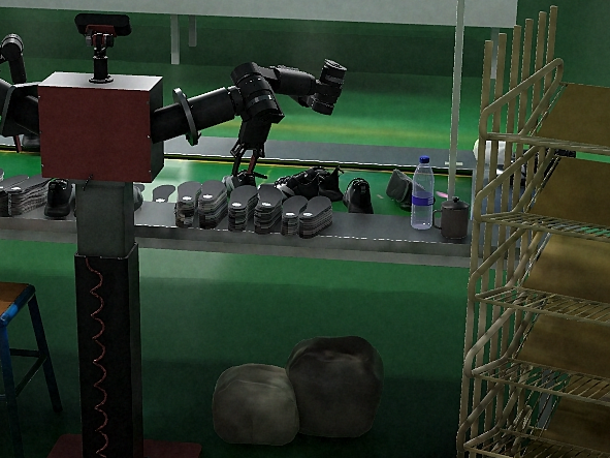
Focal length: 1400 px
Prompt: How far from the spot at pixel (476, 404) is the trolley seen at (587, 291)? I need it in feet.
Response: 1.3

Prompt: Which is nearer in depth, the spot at pixel (54, 212) or the trolley seen at (587, 291)?
Response: trolley seen at (587, 291)

Prompt: I wonder if the spot at pixel (476, 404) is further away from the camera than the spot at pixel (464, 162).
Response: no

Prompt: Say the depth of the spot at pixel (227, 395). I need it in feet.
Response: 14.6

